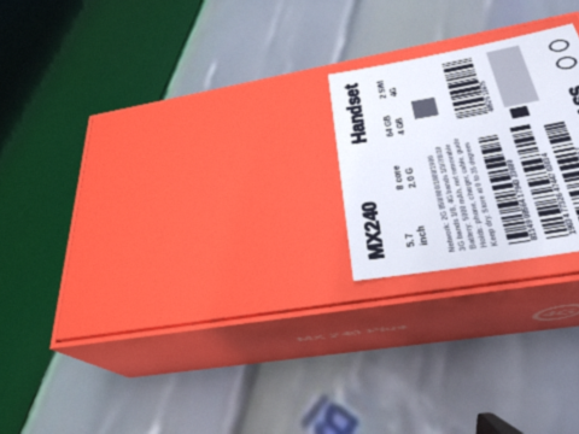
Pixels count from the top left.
Along the line the hand is pointing, how far ahead of the fingertips does the red box @ (296, 342) lie?
A: 2.9 cm
B: 5.5 cm
C: 1.6 cm
D: 0.9 cm
B

In this image, is point (399, 198) less than 4 cm from the tips of the fingers?
A: No
B: Yes
A

Find the left/right offset of the red box @ (296, 342) relative to the tips of the gripper. (Unit: cm)
Left 0.3 cm

Sideways distance, fingertips to point (565, 30)?
A: left 8.2 cm
B: right 8.2 cm
B

Compute the distance along the gripper's forward axis from the finger tips to point (565, 30).
A: 8.5 cm
B: 18.4 cm
A

